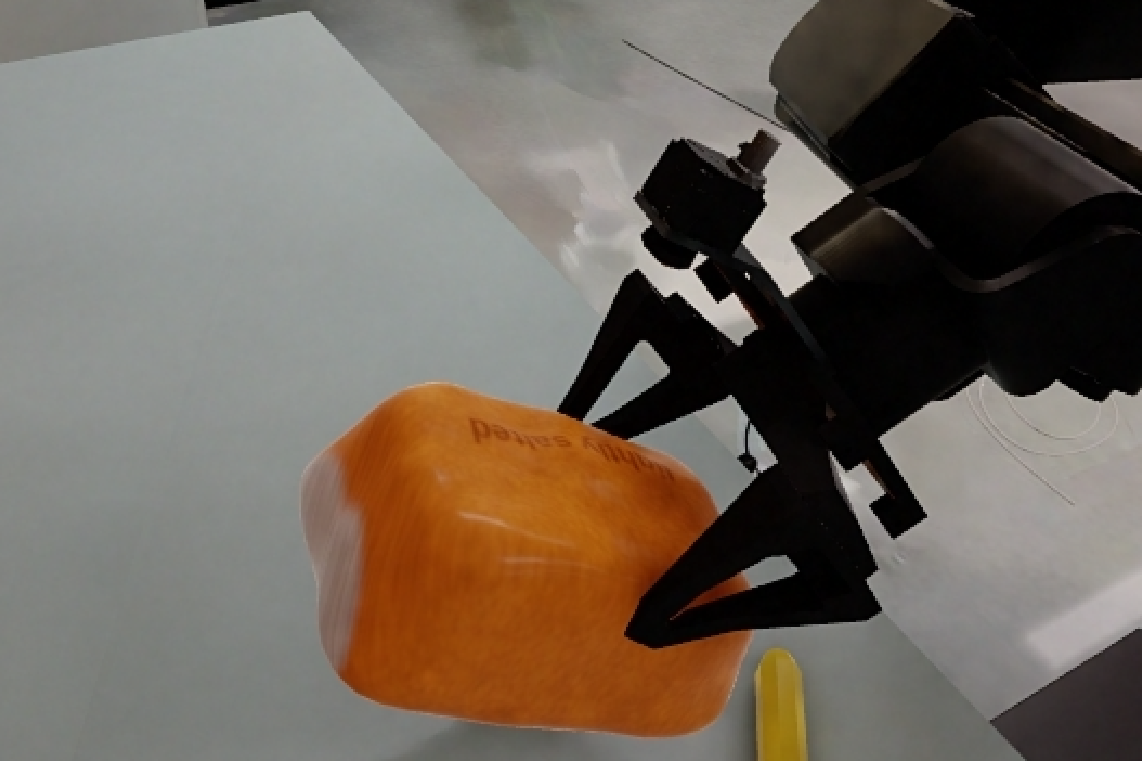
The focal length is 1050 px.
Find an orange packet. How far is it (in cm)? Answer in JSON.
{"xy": [505, 564], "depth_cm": 30.7}
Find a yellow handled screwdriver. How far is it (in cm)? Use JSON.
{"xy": [779, 679], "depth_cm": 44.2}
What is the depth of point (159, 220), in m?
0.721
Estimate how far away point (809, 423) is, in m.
0.312
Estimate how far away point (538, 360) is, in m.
0.621
